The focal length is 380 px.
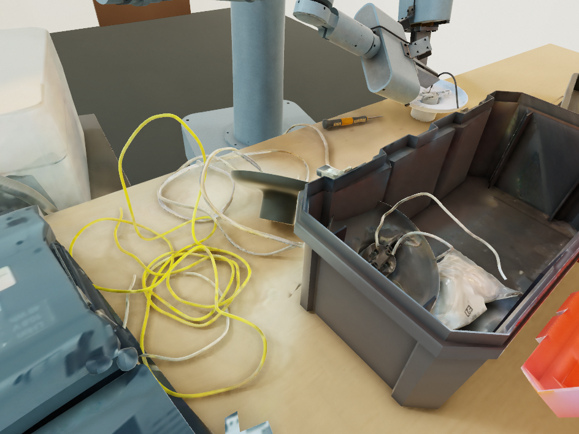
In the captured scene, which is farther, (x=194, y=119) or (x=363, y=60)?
(x=194, y=119)

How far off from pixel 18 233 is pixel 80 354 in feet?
0.564

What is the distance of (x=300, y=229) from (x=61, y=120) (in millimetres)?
427

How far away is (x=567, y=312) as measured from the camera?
288 millimetres

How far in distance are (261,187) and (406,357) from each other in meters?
0.264

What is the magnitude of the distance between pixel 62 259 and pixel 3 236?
2.97 inches

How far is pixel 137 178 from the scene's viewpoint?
5.808ft

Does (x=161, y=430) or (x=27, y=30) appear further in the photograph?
(x=27, y=30)

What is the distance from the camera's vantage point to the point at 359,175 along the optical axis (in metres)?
0.398

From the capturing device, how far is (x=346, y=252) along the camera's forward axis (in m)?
0.313

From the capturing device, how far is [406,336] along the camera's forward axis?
0.310 m

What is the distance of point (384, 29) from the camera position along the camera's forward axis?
0.614 metres

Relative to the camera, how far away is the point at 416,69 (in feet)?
2.177

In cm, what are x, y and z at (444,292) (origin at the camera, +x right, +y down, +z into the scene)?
(17.3, 8.5, 42.8)

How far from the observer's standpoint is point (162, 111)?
223.8 cm

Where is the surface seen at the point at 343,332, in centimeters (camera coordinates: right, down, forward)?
(5.6, 12.0, 39.6)

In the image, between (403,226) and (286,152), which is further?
(286,152)
